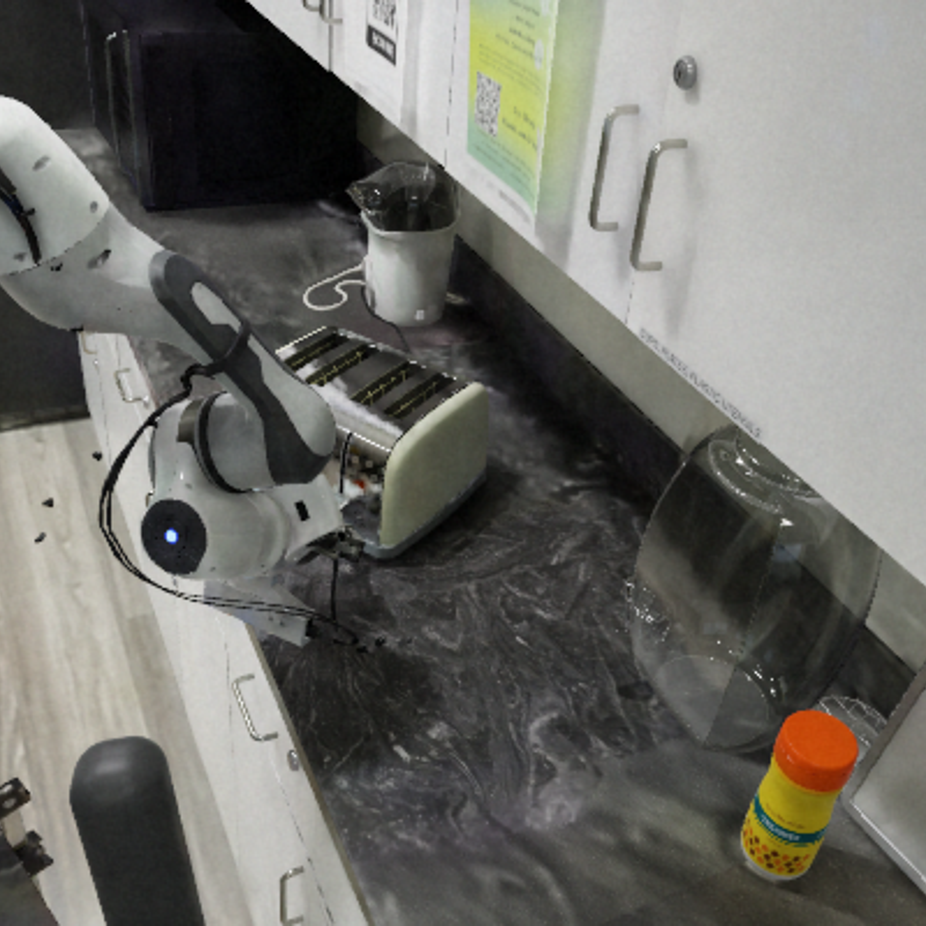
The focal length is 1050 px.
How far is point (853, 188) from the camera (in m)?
0.67
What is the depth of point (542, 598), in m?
1.31
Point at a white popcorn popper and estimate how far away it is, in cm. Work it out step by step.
Position in the image: (408, 299)
Edges: (361, 267), (448, 271)
Size in the image = √((448 − 361)² + (271 − 267)²) = 87 px
Actual size ≈ 15.1 cm
Distance = focal length × actual size / size in the image = 1050 × 15.1 / 87 = 182.2 cm
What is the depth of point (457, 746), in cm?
110.7
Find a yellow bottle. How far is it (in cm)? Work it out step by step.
Position in the image: (774, 832)
Edges: (750, 807), (823, 839)
Size in the image = √((823 − 750)² + (839 − 807)²) = 80 px
Actual size ≈ 7.1 cm
Distance = focal length × actual size / size in the image = 1050 × 7.1 / 80 = 93.2 cm
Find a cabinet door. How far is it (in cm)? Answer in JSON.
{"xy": [406, 68], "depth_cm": 126.1}
